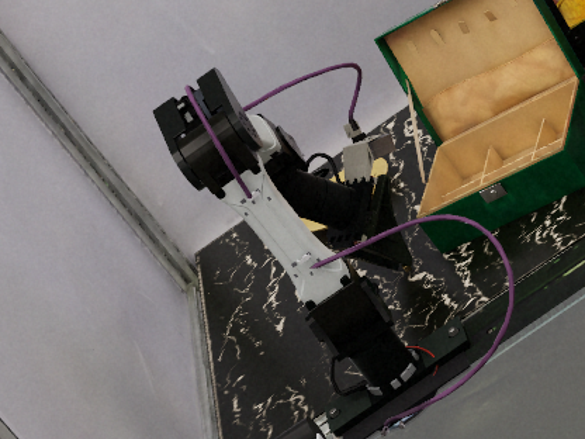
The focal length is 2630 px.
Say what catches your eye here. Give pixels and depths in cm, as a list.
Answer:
- green jewelry box [495, 85]: 346.2 cm

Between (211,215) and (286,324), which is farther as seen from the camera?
(211,215)

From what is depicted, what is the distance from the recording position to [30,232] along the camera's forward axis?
341.3 cm

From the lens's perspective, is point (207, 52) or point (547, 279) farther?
point (207, 52)

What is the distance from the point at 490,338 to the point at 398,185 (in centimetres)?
57.0

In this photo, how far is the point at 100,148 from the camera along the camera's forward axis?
3.891 m

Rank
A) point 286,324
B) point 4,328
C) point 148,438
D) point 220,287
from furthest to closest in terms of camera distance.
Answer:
1. point 220,287
2. point 286,324
3. point 148,438
4. point 4,328

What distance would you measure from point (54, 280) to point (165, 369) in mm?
284

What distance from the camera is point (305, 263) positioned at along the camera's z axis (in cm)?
310.6

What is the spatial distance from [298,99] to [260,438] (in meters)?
0.735

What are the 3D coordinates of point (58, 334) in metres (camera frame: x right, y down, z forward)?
(-0.288, 0.141, 3.240)

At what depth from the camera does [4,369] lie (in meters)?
2.965

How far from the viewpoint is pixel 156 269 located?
3907 millimetres

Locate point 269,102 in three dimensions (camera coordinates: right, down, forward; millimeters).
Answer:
(-34, -173, 3886)

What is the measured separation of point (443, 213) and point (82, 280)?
1.635ft

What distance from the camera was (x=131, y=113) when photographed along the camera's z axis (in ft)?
12.709

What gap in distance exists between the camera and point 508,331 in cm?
311.4

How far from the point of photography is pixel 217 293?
3762 mm
